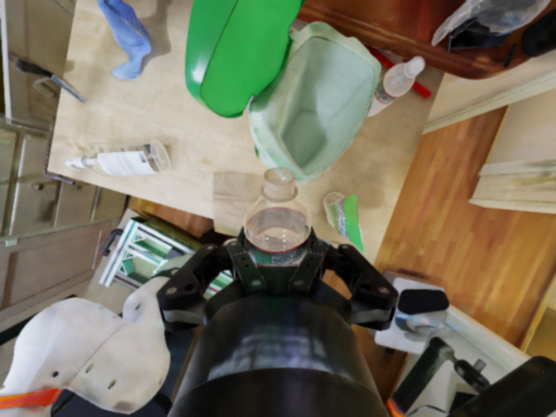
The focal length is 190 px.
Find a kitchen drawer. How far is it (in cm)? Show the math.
Location: (28, 195)
Endpoints: (29, 231), (44, 137)
Apparent span = √((44 - 29)² + (231 - 137)²) = 95 px
Actual span ≈ 45.7 cm
Depth = focal length · actual span / apparent span = 190 · 45.7 / 95 = 91.4 cm
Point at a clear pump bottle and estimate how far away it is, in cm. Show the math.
Location: (117, 158)
Endpoints: (124, 141), (126, 176)
Apparent span = √((126 - 124)² + (176 - 141)²) = 35 px
Actual span ≈ 9.5 cm
Depth = focal length · actual span / apparent span = 190 · 9.5 / 35 = 51.6 cm
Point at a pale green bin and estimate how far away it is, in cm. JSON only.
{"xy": [308, 88], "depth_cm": 48.0}
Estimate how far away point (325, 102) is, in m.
0.515
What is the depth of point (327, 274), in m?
1.556
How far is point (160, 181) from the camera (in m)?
0.577
